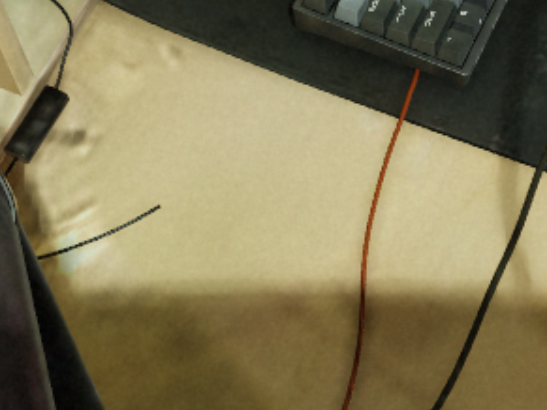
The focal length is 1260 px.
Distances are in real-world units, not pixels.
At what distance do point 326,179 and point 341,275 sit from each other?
2.85 inches

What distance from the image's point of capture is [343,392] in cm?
80.2

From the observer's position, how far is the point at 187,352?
0.820 metres

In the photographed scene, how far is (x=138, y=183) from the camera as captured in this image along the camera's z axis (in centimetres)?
87.9

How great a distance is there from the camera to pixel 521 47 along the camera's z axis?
905 mm

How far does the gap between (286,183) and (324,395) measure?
0.155 metres

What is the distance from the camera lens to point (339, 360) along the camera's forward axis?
0.812 m

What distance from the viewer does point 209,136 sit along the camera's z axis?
35.13 inches

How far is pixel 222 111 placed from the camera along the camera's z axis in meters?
0.901

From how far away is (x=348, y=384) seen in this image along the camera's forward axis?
80.4 cm

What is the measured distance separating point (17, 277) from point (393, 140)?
1.333ft

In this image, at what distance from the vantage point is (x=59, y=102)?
0.898 metres

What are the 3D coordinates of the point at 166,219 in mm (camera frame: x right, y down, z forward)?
(-74, 10, 865)

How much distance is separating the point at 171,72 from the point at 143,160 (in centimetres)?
7.5

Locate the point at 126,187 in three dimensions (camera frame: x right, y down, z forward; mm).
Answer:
(-103, -13, 878)

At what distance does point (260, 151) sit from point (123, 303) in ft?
0.478

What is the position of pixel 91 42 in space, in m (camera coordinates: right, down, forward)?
(-0.136, -0.121, 0.935)
